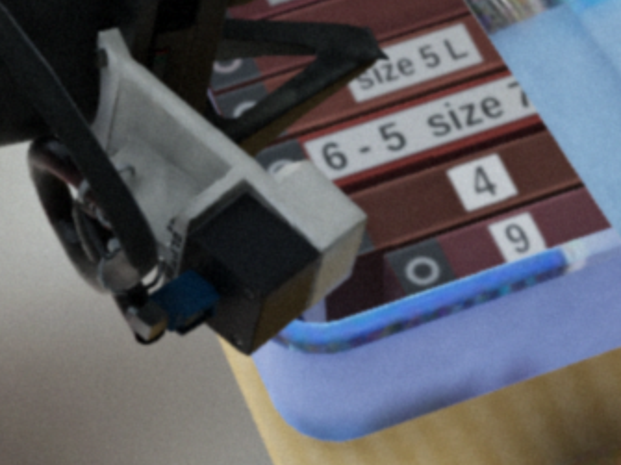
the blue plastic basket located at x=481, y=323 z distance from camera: 113.1 cm
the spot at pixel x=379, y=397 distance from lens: 115.2 cm
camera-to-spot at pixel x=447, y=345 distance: 113.6 cm
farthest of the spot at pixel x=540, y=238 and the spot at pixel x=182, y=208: the spot at pixel x=540, y=238
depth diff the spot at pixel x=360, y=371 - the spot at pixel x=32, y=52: 36.6 cm
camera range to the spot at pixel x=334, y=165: 116.9 cm
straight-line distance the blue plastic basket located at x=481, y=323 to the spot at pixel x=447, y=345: 1.6 cm
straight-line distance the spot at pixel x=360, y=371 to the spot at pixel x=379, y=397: 2.9 cm
